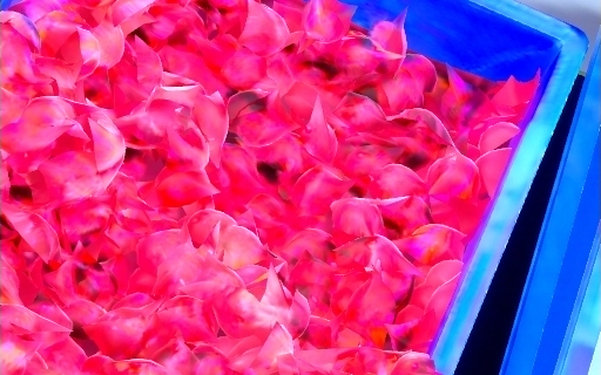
How far off is pixel <308, 204> from whoever took this picture? Answer: 1.166 meters
Camera-to-pixel <518, 335> range? Answer: 1.097 meters
Depth estimate for pixel <316, 346>, please. Answer: 1.117 meters
Tell me the distance from the viewpoint to pixel <398, 347>. Answer: 1.111 meters
What distance is pixel <261, 272> from the camera at? Answer: 1.116 meters
What's the distance from my viewpoint to pixel <113, 312>? Answer: 1.087 meters
In this picture, how far from the camera is pixel <146, 124>? Answer: 1.133 meters
